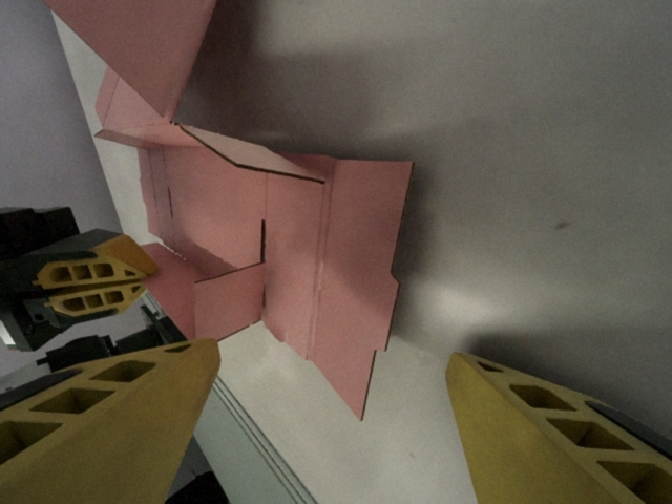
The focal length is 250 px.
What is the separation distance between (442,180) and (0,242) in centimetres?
28.7

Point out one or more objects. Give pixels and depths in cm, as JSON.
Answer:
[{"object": "pink cardboard box", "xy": [332, 284], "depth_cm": 10.4}]

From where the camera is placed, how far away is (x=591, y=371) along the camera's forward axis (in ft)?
0.230

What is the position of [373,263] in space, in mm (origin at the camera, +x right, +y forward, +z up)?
(12, 83, -4)

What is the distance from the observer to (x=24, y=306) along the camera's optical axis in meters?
0.176

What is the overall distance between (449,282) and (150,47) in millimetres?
135

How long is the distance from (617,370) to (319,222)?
10.1cm

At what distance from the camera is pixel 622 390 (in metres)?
0.067

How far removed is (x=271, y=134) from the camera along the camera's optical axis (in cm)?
13.4

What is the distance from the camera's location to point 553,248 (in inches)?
2.68

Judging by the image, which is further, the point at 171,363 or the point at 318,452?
the point at 318,452

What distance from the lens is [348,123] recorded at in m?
0.100

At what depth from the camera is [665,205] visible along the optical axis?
54mm

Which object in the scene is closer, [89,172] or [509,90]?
[509,90]

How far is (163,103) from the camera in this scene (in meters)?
0.093

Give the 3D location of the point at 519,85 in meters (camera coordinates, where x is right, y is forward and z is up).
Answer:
(0.047, 0.064, 0.043)

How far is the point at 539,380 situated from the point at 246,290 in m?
0.119

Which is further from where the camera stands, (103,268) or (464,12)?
(103,268)
